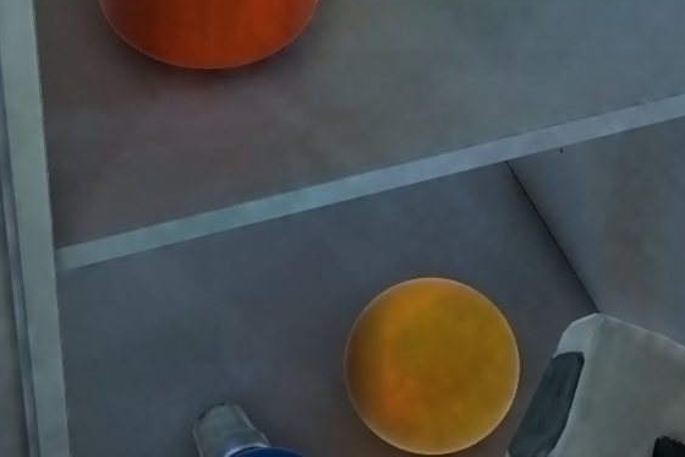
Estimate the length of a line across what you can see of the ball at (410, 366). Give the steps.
Real span ≈ 6.3 cm
Opposite edges: (343, 366), (519, 366)
Span in pixels = 519 − 343 = 176 px
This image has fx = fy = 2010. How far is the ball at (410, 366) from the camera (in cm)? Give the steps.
Depth = focal length × real span / span in pixels = 2010 × 6.3 / 176 = 71.9 cm
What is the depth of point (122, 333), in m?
0.777
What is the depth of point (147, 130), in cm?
51.3
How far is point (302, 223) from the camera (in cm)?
82.1
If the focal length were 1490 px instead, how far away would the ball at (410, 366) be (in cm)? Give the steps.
Depth = focal length × real span / span in pixels = 1490 × 6.3 / 176 = 53.3 cm
